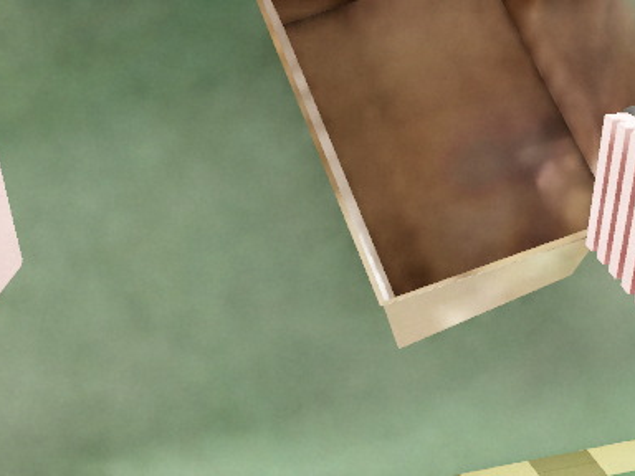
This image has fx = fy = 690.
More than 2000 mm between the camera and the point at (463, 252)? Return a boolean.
false
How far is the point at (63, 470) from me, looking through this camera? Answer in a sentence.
Looking through the camera, the point at (63, 470) is about 950 mm away.
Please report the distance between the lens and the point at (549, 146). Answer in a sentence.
Along the camera's viewing axis, the point at (549, 146) is 890 mm out.
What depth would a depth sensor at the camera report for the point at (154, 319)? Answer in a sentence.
The point at (154, 319) lies at roughly 950 mm from the camera.
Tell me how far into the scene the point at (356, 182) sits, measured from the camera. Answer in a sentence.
The z-distance from the camera to the point at (356, 182) is 921 mm.
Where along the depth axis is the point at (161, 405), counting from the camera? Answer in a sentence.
The image puts the point at (161, 405) at a depth of 939 mm.
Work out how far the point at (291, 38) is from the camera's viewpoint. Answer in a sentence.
In camera coordinates, the point at (291, 38) has a depth of 949 mm.
